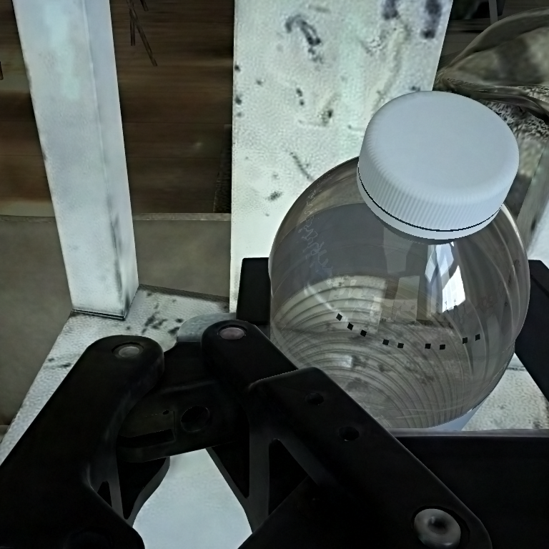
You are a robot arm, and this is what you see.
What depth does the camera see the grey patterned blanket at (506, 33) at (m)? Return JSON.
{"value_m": 0.504}
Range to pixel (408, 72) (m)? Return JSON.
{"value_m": 0.266}
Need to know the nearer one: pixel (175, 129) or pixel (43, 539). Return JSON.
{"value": "pixel (43, 539)"}
